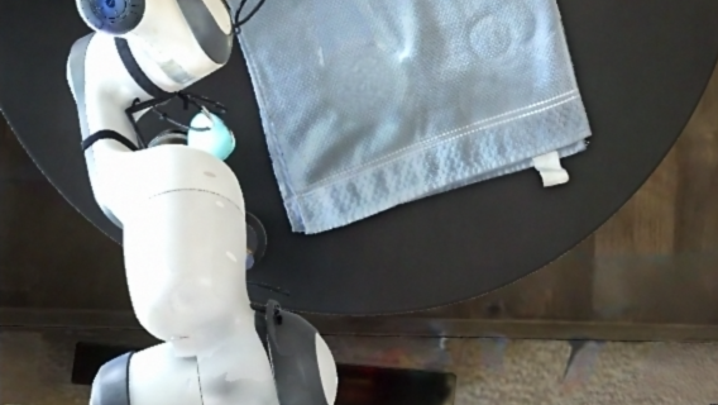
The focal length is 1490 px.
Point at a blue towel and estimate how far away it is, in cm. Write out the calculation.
Location: (388, 28)
Edges: (260, 117), (566, 36)
Size in the image = sqrt((566 - 260)^2 + (117 - 36)^2) = 317 px
Real size: about 42.3 cm
Depth = focal length * real size / size in the image = 1490 * 42.3 / 317 = 198.8 cm
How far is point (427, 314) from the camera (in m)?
2.743
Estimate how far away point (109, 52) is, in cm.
152.8
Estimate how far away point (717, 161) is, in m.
2.828
